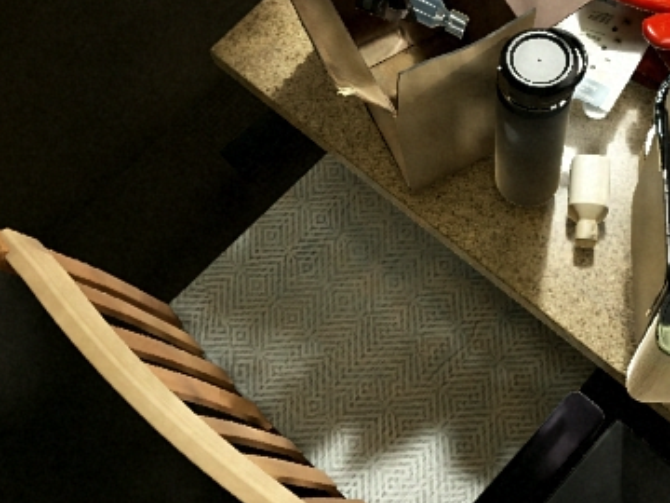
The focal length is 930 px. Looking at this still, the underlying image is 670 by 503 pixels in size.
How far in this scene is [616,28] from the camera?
106.1cm

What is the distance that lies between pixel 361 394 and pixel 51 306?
1.470 ft

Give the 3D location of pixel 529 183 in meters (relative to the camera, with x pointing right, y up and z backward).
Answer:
(0.210, 0.073, -0.988)

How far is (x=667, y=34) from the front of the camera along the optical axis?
95.8 centimetres

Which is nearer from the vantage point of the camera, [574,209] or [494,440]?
[574,209]

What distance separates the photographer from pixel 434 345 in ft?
3.952

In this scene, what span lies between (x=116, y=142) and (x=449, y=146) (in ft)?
4.412

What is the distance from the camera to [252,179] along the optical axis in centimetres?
210.3

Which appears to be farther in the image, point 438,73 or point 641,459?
point 641,459

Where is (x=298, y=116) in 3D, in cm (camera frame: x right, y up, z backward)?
(-4.3, 16.3, -113.8)

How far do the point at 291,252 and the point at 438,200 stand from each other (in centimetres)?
28.7

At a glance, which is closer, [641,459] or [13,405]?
[641,459]

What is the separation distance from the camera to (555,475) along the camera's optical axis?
3.189ft

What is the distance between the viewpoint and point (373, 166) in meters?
1.097

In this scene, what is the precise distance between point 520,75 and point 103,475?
54.62 inches

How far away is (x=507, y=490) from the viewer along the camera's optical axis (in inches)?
38.10

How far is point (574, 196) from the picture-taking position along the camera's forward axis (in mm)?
998
